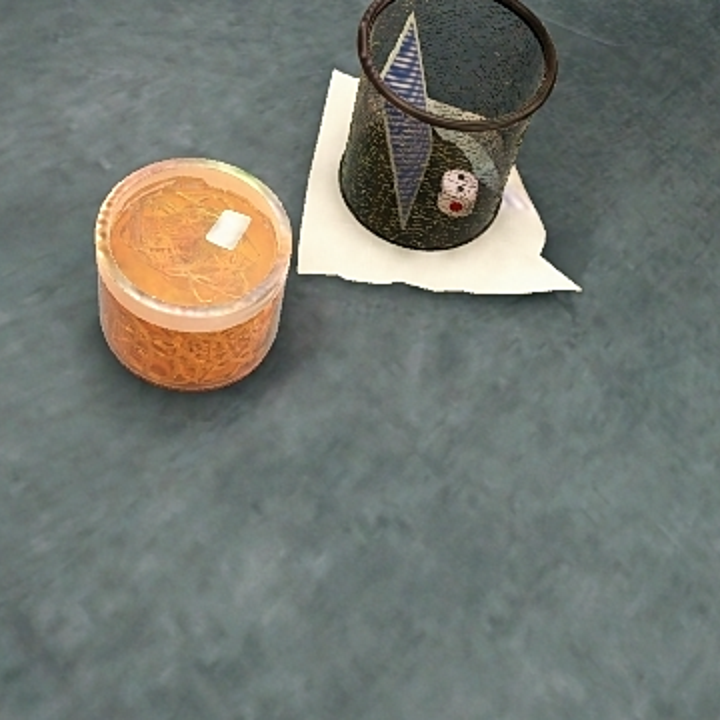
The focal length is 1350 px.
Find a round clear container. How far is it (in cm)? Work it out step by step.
Location: (145, 351)
Edge pixels: (102, 328), (273, 338)
Span in pixels = √((273 - 102)² + (338 - 328)²) = 171 px
Physical span ≈ 7.4 cm
Distance = focal length · physical span / span in pixels = 1350 · 7.4 / 171 = 58.4 cm
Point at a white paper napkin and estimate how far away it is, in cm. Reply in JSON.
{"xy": [521, 241], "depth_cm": 65.4}
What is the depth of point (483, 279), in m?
0.641
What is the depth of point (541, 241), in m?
0.657
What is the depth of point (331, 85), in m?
0.692
